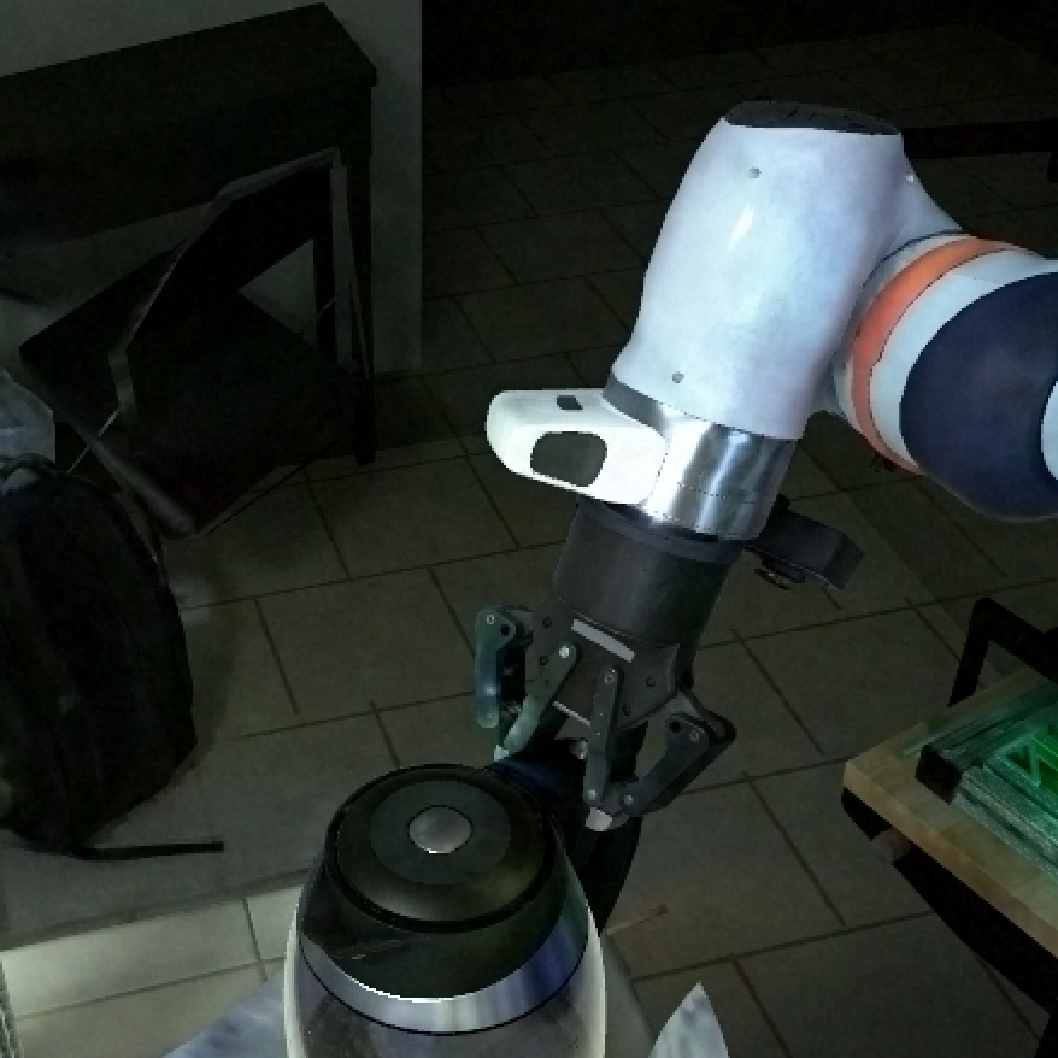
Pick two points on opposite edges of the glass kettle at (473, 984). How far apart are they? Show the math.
Real size ≈ 14.9 cm
Opposite edges: (286, 954), (604, 1005)
Apparent size = sqrt((604 - 286)^2 + (1005 - 954)^2) = 322 px
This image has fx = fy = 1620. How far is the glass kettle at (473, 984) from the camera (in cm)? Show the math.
Distance from the camera = focal length * real size / apparent size = 1620 * 14.9 / 322 = 75.0 cm
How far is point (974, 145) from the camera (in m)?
1.46
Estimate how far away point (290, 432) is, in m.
2.33
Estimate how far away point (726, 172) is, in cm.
65.6
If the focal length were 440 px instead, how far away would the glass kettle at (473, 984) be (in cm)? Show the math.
Distance from the camera = focal length * real size / apparent size = 440 * 14.9 / 322 = 20.4 cm
